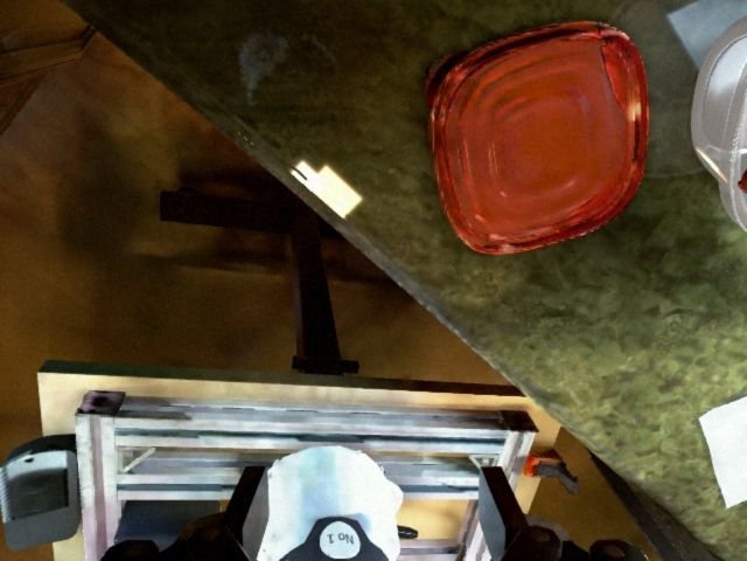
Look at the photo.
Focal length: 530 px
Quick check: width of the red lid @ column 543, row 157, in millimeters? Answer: Approx. 166 mm
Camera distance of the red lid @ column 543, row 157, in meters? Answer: Approx. 0.40 m
